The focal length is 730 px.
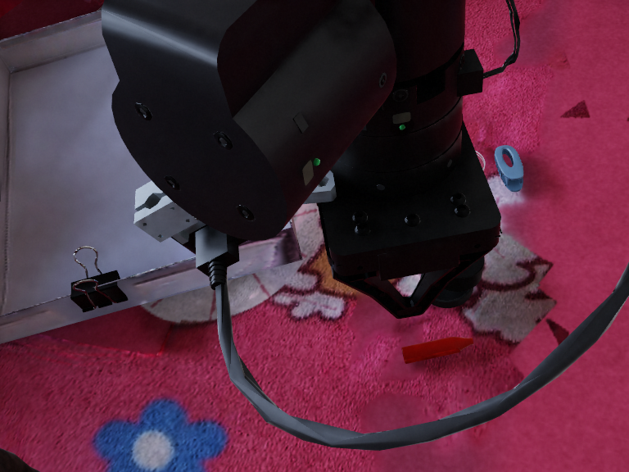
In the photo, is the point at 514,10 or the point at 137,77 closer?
the point at 137,77

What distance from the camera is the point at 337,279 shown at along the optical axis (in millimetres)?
303

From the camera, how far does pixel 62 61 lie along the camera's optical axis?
0.638m

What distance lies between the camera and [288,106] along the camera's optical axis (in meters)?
0.178

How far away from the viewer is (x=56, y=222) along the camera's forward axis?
0.526m

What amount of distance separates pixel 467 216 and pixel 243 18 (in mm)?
142

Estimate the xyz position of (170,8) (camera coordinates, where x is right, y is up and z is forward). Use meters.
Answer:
(-0.032, 0.051, 0.163)

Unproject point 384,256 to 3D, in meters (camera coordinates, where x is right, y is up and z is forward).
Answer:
(0.026, -0.007, 0.273)

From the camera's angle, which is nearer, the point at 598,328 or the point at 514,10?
the point at 598,328

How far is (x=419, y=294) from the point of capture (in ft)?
1.158

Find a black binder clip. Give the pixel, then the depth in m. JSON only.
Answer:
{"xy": [105, 293], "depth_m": 0.449}

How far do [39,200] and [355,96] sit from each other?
0.408 m

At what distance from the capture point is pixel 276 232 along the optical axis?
0.196m

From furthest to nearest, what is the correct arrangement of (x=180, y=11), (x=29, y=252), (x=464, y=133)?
1. (x=29, y=252)
2. (x=464, y=133)
3. (x=180, y=11)

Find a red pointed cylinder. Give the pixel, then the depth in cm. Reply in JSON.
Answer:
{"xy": [450, 343], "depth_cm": 41.1}

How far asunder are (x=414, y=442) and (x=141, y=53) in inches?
4.92

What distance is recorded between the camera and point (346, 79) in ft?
0.626

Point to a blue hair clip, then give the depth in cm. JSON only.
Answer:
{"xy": [510, 174], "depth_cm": 46.9}

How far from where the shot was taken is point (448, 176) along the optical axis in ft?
0.946

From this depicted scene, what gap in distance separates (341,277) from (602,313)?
0.445 ft
